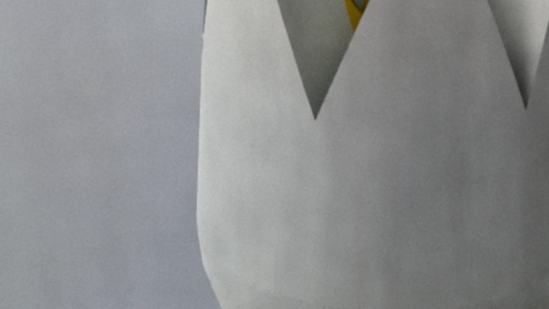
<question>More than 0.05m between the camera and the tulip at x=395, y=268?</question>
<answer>Yes</answer>
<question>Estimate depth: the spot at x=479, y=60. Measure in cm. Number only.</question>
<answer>7.0</answer>
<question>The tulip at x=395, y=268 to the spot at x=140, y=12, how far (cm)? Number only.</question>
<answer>27.4</answer>
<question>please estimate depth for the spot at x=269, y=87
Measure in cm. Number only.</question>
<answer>7.4</answer>
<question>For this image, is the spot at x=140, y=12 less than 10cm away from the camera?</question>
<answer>No</answer>
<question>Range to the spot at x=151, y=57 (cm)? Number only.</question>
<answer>34.7</answer>
